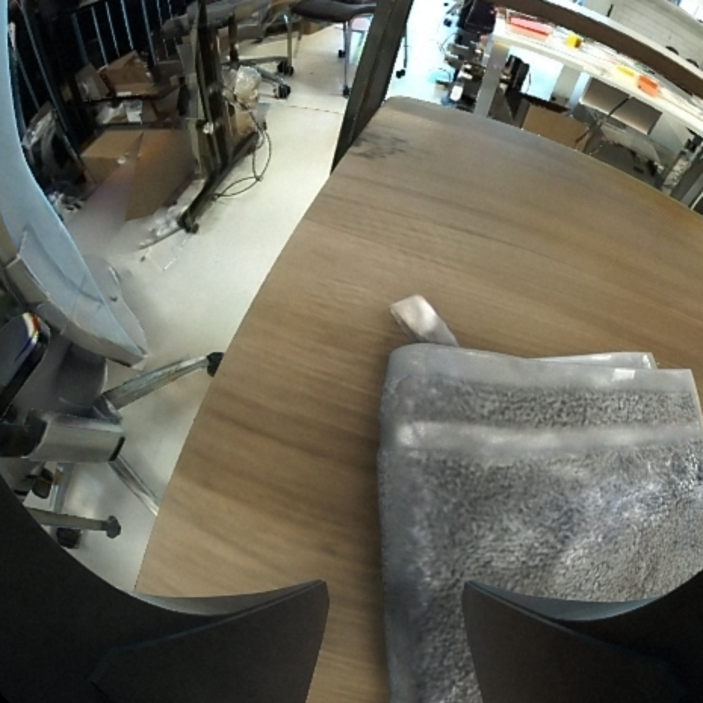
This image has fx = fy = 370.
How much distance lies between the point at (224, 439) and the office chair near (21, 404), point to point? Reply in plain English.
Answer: The distance of the point at (224, 439) from the office chair near (21, 404) is about 490 millimeters.
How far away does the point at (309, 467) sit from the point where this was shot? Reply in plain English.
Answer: The z-distance from the camera to the point at (309, 467) is 143 millimeters.
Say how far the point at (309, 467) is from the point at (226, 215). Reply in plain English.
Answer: The distance separating the point at (309, 467) and the point at (226, 215) is roughly 1223 millimeters.
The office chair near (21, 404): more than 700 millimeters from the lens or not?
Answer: no
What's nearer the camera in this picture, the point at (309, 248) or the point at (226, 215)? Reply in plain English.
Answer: Comparing the point at (309, 248) and the point at (226, 215), the smaller distance from the camera belongs to the point at (309, 248).
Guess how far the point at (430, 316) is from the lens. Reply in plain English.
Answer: The point at (430, 316) is at a depth of 149 millimeters.
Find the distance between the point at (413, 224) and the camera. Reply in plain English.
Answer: From the lens, the point at (413, 224) is about 202 millimeters away.
